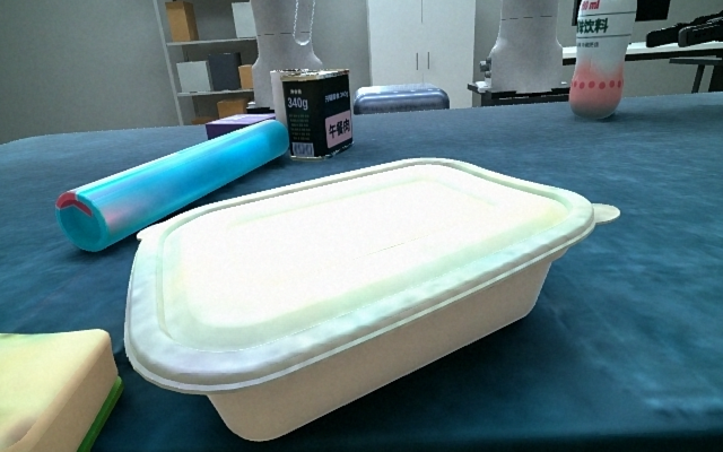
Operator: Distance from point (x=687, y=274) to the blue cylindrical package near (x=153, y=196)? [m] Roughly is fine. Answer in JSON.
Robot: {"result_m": 0.35}
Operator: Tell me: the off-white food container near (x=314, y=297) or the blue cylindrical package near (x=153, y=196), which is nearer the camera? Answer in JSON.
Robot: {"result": "off-white food container"}
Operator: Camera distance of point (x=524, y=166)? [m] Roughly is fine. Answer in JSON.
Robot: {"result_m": 0.44}
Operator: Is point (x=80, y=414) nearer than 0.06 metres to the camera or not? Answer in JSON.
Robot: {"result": false}
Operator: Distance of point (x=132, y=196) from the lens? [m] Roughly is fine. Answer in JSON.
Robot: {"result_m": 0.31}
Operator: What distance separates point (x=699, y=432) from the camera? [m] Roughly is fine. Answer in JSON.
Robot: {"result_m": 0.15}
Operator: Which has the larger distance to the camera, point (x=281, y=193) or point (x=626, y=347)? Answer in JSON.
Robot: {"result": "point (x=281, y=193)"}
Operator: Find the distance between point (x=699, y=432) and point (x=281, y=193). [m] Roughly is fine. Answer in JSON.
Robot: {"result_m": 0.20}
